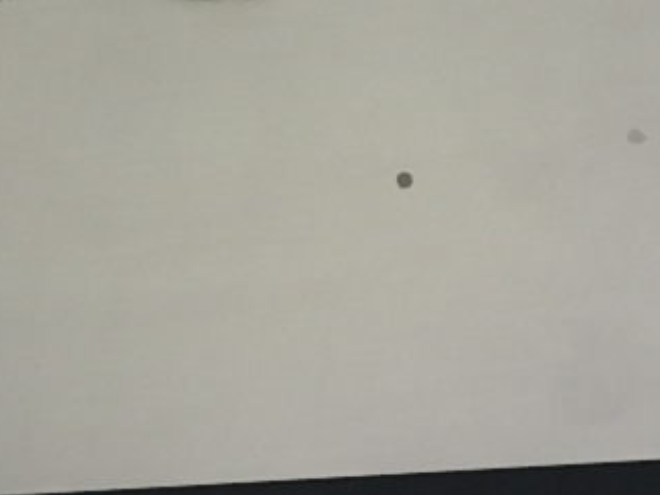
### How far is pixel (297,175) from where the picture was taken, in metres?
0.403 m

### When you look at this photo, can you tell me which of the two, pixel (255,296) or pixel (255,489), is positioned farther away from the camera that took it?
Pixel (255,296)

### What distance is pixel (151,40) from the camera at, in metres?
0.417 m

